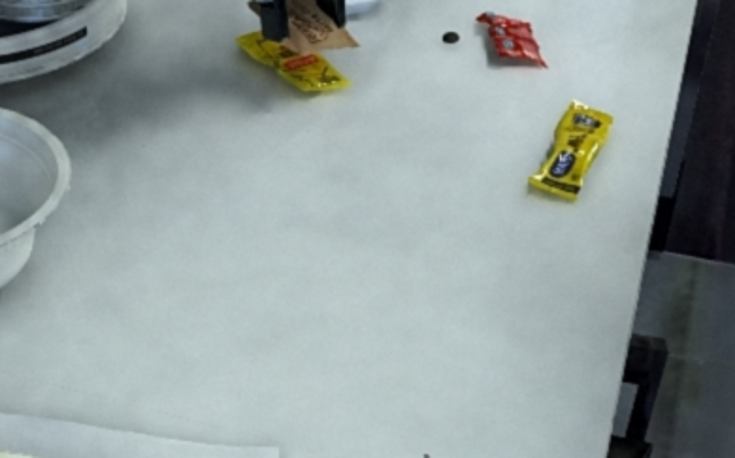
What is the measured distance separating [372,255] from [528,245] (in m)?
0.087

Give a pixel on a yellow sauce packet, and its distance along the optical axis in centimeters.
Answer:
(562, 164), 84.5 centimeters

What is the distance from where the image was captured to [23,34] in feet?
2.868

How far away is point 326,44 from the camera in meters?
0.888

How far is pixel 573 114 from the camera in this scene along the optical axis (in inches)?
35.43

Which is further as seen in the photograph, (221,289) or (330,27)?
(330,27)

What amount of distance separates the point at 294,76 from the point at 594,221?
0.222m

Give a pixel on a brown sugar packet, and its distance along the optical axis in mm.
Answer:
(308, 19), 901 mm

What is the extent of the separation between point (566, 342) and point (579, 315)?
2.4 centimetres

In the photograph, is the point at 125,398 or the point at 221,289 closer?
the point at 125,398

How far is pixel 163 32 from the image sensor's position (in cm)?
96.5

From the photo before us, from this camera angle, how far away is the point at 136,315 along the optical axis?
707 mm

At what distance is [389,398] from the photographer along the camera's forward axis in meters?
0.671

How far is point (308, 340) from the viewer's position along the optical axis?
70.2 cm

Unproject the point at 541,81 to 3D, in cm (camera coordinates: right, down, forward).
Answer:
(11.2, -9.5, 94.5)

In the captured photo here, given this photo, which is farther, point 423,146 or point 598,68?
point 598,68

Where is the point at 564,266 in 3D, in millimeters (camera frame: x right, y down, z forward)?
(104, 20, 772)

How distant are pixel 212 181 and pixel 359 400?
20.1 cm

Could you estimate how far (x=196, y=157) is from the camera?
0.836 m
